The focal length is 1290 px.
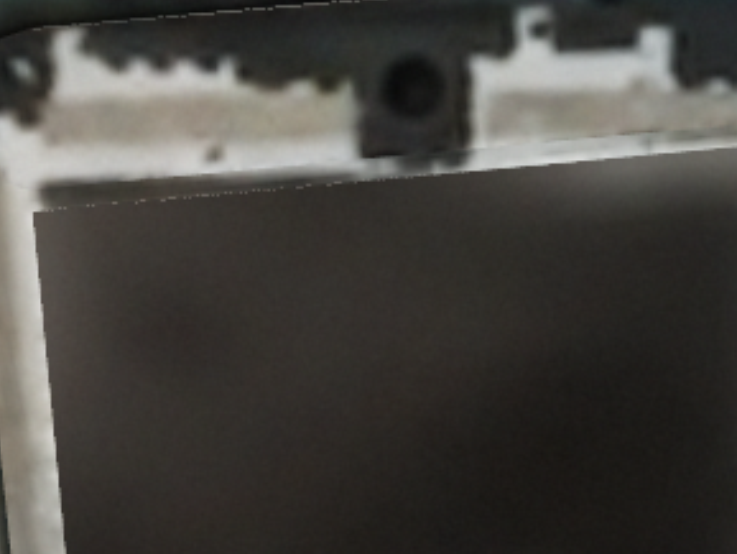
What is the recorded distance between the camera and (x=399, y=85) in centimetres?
9.9

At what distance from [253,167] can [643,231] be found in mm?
31

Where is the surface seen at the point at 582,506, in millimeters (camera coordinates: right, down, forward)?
(18, 19, 104)

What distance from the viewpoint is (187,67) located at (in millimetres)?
100

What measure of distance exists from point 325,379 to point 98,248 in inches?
0.78

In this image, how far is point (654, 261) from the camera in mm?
101

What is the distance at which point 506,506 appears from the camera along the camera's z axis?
10.5 cm

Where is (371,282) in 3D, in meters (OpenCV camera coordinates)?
(0.000, 0.000, 0.102)

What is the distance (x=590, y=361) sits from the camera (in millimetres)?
102

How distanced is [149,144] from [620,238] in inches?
1.45

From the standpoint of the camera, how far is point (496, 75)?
99mm

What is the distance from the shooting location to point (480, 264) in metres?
0.10

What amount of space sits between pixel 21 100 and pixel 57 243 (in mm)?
11

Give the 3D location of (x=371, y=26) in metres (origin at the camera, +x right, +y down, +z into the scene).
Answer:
(0.000, -0.019, 0.099)

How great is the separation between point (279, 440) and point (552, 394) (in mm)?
22

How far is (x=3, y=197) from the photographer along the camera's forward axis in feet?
0.34

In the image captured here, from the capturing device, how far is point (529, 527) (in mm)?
105

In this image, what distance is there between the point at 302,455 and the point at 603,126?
0.116ft
